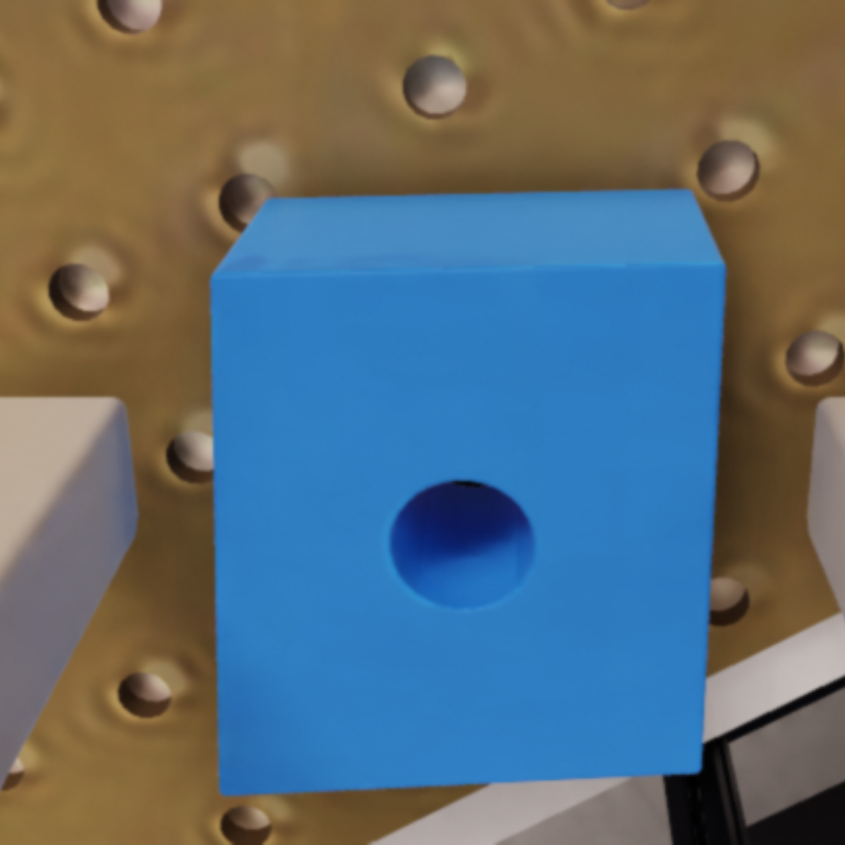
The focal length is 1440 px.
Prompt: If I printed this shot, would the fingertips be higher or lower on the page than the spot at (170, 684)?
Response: higher

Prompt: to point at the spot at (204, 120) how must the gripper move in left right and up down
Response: left 3.1 cm, up 3.6 cm

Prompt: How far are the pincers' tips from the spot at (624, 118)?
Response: 4.5 cm

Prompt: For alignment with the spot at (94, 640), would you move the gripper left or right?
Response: left

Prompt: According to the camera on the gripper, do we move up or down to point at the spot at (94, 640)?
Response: down

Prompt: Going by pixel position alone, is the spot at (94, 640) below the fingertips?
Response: yes

